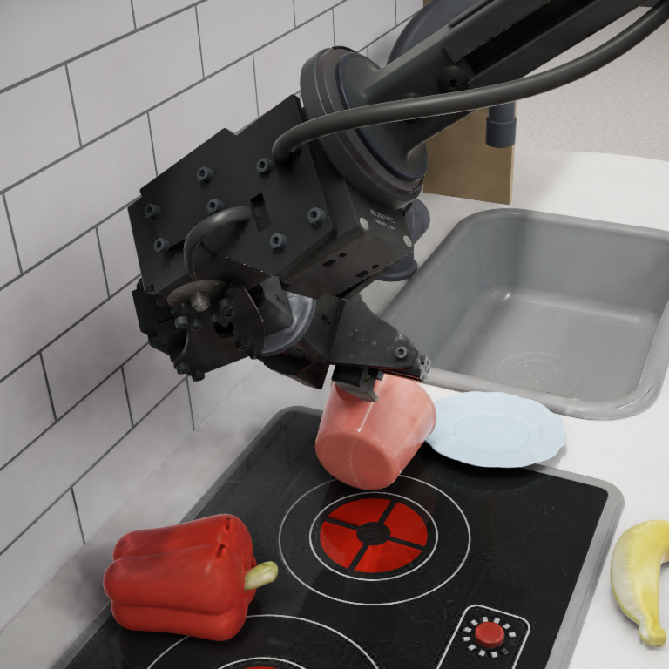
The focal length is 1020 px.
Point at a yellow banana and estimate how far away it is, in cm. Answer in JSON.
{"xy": [645, 556], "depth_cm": 44.1}
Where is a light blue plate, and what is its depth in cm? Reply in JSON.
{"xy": [487, 422], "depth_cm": 55.5}
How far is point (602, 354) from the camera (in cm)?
72.7
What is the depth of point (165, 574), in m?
0.415
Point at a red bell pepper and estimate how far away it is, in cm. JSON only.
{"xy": [211, 574], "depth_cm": 40.8}
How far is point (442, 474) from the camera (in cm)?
52.0
